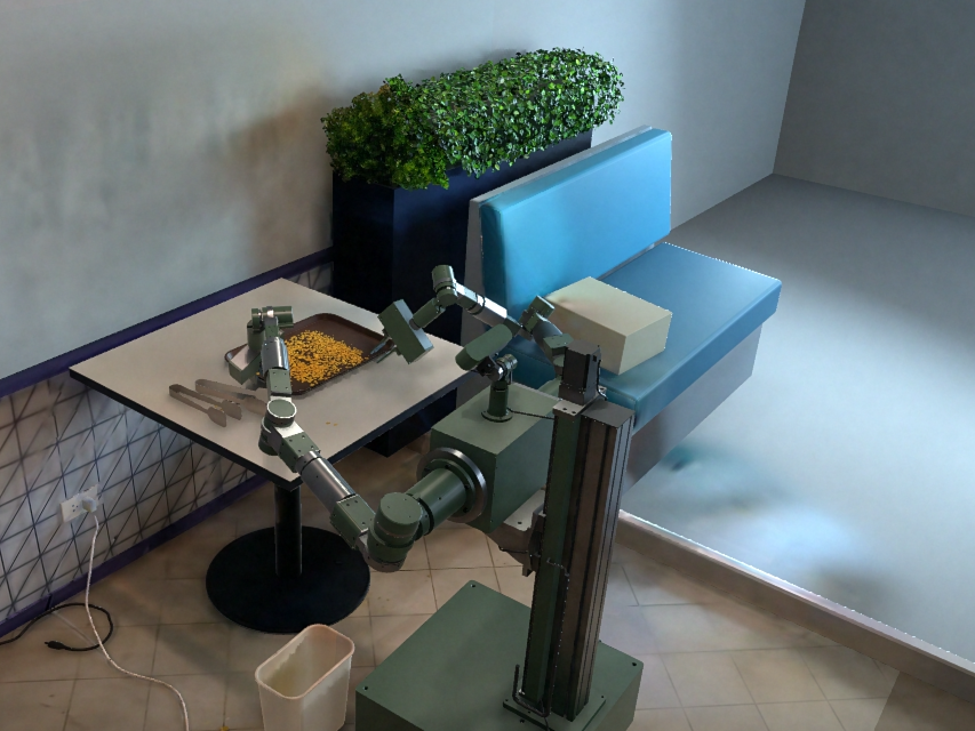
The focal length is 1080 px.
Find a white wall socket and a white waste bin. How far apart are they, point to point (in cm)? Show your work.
White wall socket: pixel (89, 499), depth ≈ 305.3 cm
White waste bin: pixel (311, 658), depth ≈ 274.1 cm
Difference in the image plane ≈ 75.1 cm
Depth difference = 305.3 - 274.1 = 31.2 cm
Total distance = sqrt(difference in the image plane^2 + depth difference^2) = sqrt(75.1^2 + 31.2^2) = 81.3 cm
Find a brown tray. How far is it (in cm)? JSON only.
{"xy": [367, 338], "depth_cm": 302.3}
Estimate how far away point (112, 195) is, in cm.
281.0
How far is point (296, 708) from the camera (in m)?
2.516
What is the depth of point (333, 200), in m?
3.397
